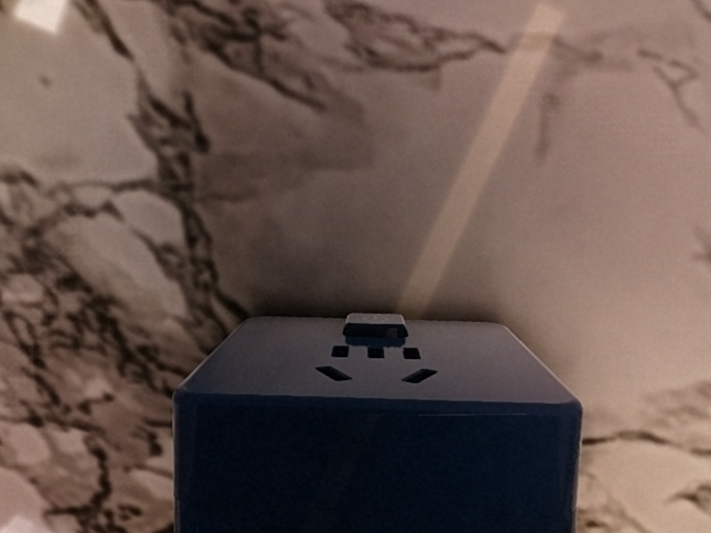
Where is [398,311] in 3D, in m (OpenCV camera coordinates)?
(0.010, 0.010, 0.146)

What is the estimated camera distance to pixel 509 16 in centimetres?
13.8

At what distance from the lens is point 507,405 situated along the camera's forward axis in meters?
0.088

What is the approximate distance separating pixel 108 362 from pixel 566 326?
0.350ft

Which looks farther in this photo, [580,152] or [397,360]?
[580,152]

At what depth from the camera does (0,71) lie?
5.61 inches

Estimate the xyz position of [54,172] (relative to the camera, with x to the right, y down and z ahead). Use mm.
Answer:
(-69, -21, 145)

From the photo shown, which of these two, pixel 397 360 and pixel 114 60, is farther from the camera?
pixel 114 60

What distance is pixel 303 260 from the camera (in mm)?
146

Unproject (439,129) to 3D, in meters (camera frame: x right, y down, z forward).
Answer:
(0.019, -0.031, 0.141)

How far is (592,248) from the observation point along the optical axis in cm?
14.4

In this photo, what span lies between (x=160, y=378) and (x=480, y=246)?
0.264ft

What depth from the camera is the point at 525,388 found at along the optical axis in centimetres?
9.5

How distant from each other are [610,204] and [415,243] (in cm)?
4.4

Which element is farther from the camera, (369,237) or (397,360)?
(369,237)

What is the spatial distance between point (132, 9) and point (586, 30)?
0.099 metres

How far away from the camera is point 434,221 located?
0.144 meters

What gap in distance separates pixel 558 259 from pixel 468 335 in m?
0.031

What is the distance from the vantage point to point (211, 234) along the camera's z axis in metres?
0.146

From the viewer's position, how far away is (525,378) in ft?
0.328

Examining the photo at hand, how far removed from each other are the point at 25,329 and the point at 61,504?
0.044m
